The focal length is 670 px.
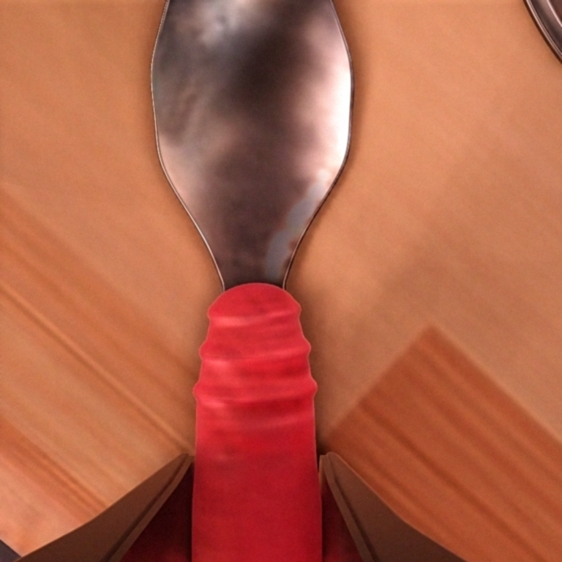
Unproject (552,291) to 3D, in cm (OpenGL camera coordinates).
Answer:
(4.5, -0.2, -11.2)

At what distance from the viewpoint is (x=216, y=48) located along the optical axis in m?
0.104

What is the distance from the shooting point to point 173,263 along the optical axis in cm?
11.3

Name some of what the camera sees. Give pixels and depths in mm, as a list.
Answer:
- spoon (238,104): 107 mm

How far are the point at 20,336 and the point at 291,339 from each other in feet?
0.156

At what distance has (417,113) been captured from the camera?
109 millimetres

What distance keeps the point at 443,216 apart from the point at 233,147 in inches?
1.42

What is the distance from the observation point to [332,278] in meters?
0.113

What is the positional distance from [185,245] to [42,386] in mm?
35

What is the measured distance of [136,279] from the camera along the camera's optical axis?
11.3 cm

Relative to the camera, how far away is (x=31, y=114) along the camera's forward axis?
0.111m

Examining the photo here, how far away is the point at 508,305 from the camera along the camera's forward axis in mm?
113

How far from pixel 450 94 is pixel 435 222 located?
2.1 centimetres

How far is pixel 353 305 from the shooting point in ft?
0.371

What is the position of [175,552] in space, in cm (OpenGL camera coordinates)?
(-1.4, -3.6, -9.0)

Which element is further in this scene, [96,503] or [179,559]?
[96,503]
